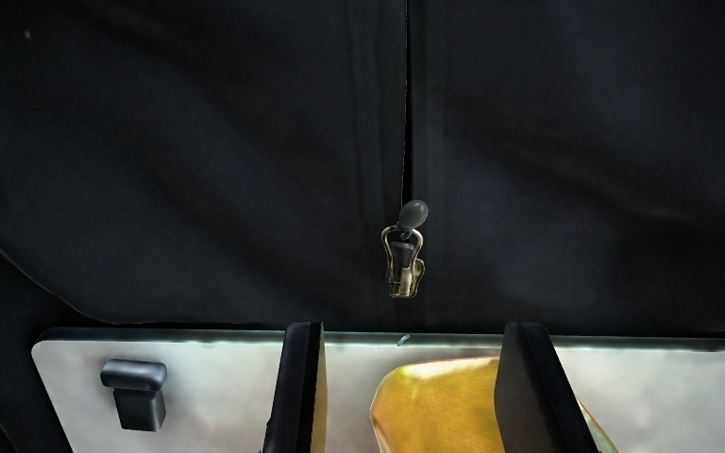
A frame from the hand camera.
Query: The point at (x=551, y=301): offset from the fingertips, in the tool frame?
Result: Right 0.047 m, down 0.030 m, forward 0.057 m.
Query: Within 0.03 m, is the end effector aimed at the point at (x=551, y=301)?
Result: No.
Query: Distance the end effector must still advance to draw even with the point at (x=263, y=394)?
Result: Approx. 0.057 m.
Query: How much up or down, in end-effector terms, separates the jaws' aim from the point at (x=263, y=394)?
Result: Down 0.067 m.
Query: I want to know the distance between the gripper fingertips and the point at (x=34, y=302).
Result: Approx. 0.137 m.
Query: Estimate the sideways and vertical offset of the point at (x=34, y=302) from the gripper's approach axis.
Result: Left 0.114 m, down 0.038 m.
